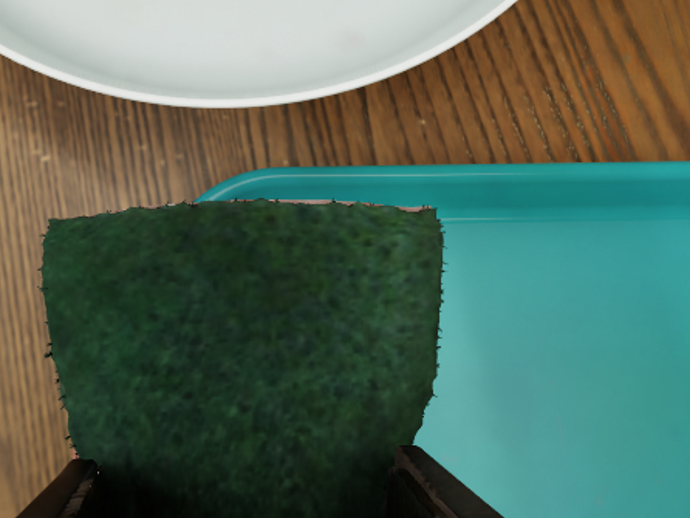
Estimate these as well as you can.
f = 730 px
Comparing the green sponge at (194, 379) and the spot at (500, 48), the more distant object is the spot at (500, 48).
Comparing the spot at (557, 325) and the spot at (110, 381), the more distant object is the spot at (557, 325).
Comparing the spot at (396, 221) and the spot at (62, 144), the more distant object is the spot at (62, 144).
By my estimate, the spot at (662, 240) is 12 inches from the camera.
Going straight from the spot at (396, 221) to the spot at (62, 144) covers 8 inches.
Relative to the camera, the spot at (596, 373) sits at a depth of 11 inches.
The 3D distance between the spot at (500, 48) and the green sponge at (194, 379) comes to 9 inches.
